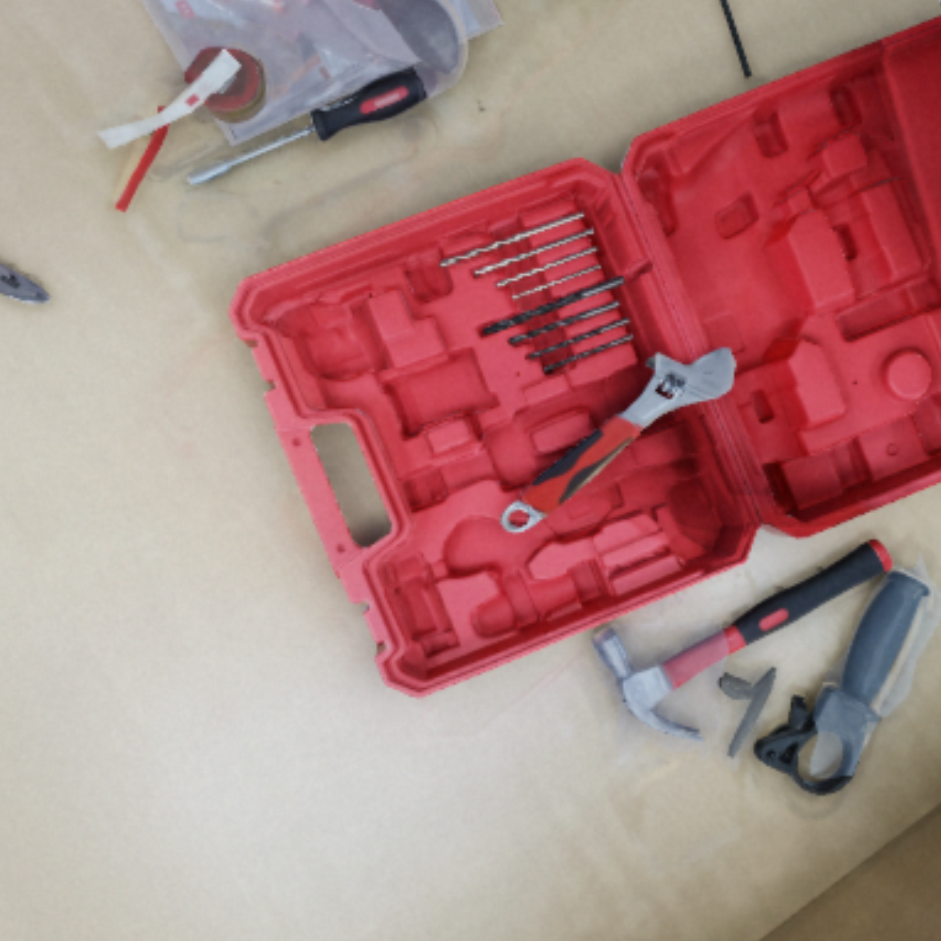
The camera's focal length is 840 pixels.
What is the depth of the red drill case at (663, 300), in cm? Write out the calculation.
Real span ≈ 26.6 cm
Edge pixels: (612, 172), (756, 531)
Span in the image = √((756 − 612)² + (531 − 172)²) = 387 px
Distance = focal length × real span / span in the image = 840 × 26.6 / 387 = 57.7 cm
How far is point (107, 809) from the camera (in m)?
0.601
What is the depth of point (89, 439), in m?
0.603
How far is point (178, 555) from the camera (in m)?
0.605
